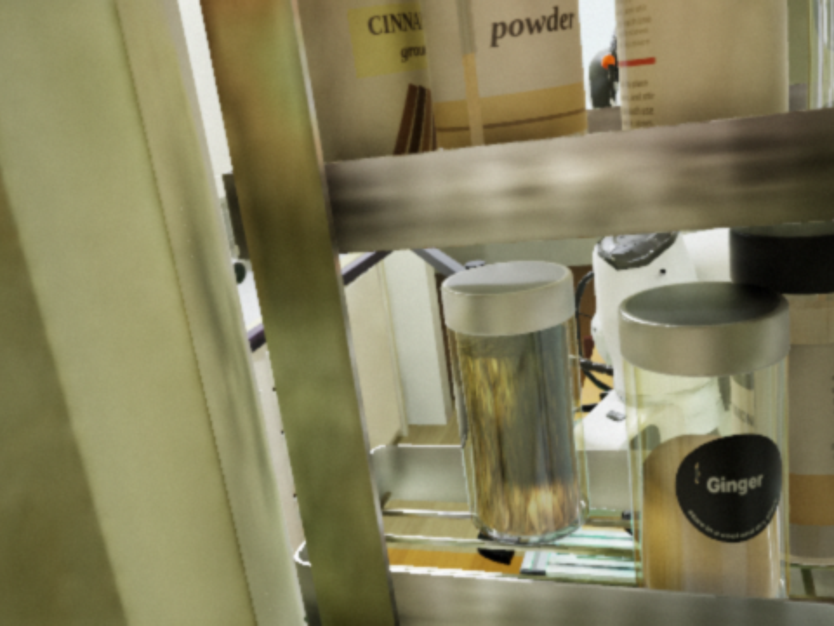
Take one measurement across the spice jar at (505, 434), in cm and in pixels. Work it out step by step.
Actual size ≈ 4.2 cm
Edge pixels: (460, 439), (583, 426)
Apparent size = sqrt((583 - 460)^2 + (439 - 426)^2) = 124 px
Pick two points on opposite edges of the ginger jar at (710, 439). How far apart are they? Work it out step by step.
Actual size ≈ 4.2 cm
Edge pixels: (627, 439), (788, 439)
Apparent size = 788 - 627 = 161 px
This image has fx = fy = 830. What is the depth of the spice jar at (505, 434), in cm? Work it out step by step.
Depth = focal length * actual size / apparent size = 830 * 4.2 / 124 = 28.1 cm
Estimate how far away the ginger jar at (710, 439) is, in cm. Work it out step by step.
Depth = focal length * actual size / apparent size = 830 * 4.2 / 161 = 21.7 cm
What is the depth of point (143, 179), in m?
0.225
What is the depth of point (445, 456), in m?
0.334
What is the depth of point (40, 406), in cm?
25.0
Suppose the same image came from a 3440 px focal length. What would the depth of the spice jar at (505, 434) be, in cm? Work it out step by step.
Depth = focal length * actual size / apparent size = 3440 * 4.2 / 124 = 116.5 cm
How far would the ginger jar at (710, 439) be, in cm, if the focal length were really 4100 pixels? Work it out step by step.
Depth = focal length * actual size / apparent size = 4100 * 4.2 / 161 = 107.0 cm
